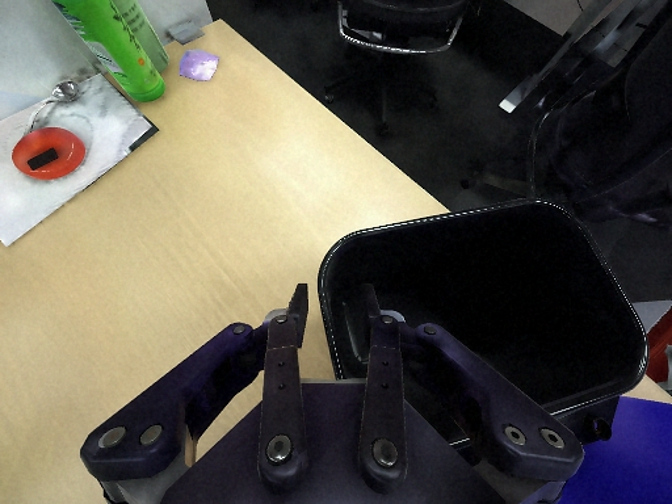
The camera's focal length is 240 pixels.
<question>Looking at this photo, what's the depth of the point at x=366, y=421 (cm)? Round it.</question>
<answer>approximately 6 cm</answer>
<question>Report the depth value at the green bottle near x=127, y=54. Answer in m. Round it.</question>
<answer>approximately 0.37 m</answer>
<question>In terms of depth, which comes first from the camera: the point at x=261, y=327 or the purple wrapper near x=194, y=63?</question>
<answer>the point at x=261, y=327</answer>
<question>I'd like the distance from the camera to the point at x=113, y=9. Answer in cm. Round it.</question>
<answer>approximately 33 cm</answer>
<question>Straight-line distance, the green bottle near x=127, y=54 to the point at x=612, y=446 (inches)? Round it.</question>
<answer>approximately 27 in</answer>
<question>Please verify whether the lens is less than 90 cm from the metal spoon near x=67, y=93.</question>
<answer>yes</answer>
